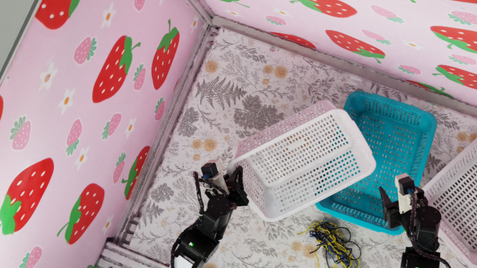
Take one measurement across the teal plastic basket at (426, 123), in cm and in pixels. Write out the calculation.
Actual size ~ 36.1 cm
Edge pixels: (357, 224), (395, 100)
Apparent size = sqrt((395 - 357)**2 + (224 - 100)**2) = 130 px
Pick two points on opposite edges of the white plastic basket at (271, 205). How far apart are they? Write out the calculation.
Actual size ~ 25.5 cm
Edge pixels: (278, 121), (319, 201)
Apparent size = sqrt((319 - 278)**2 + (201 - 121)**2) = 90 px
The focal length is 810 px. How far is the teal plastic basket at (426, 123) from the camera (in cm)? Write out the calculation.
Depth = focal length * actual size / apparent size = 810 * 36.1 / 130 = 224.9 cm
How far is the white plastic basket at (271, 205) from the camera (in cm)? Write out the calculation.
Depth = focal length * actual size / apparent size = 810 * 25.5 / 90 = 229.5 cm
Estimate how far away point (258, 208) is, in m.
2.18
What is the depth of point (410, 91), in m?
2.42
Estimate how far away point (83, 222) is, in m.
2.15
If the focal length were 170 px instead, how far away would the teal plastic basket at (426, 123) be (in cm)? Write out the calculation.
Depth = focal length * actual size / apparent size = 170 * 36.1 / 130 = 47.2 cm
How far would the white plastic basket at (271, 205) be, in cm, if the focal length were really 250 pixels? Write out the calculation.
Depth = focal length * actual size / apparent size = 250 * 25.5 / 90 = 70.8 cm
